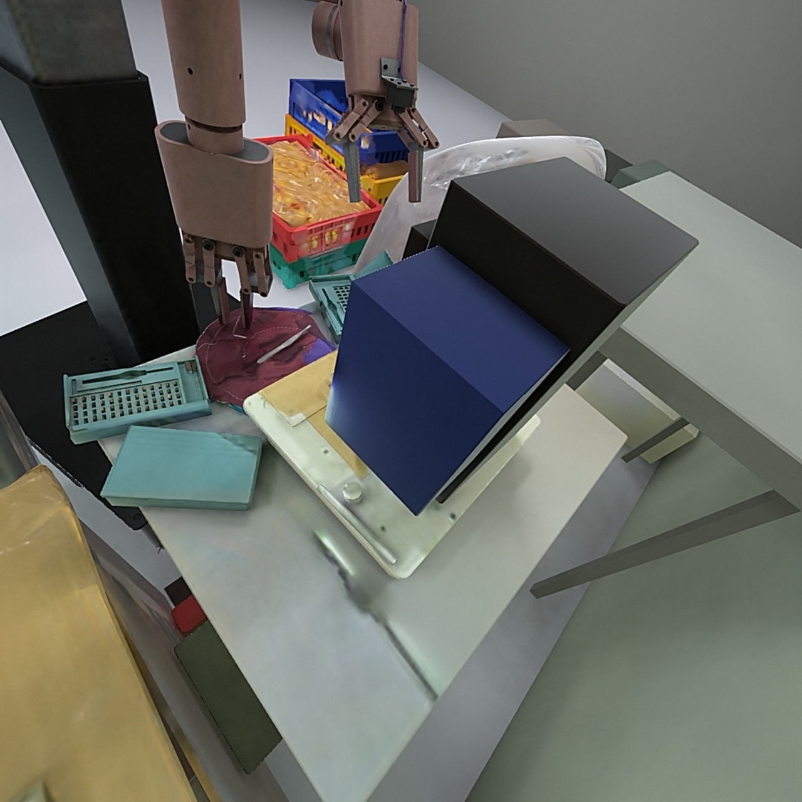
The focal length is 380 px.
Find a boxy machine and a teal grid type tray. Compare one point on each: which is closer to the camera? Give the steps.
Boxy machine: at (405, 473), depth ~ 23.6 cm
Teal grid type tray: at (80, 388), depth ~ 37.4 cm
Comparison: 23.6 < 37.4
Closer: boxy machine
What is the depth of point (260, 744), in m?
0.52
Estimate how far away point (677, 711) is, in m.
0.61
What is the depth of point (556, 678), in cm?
95.1
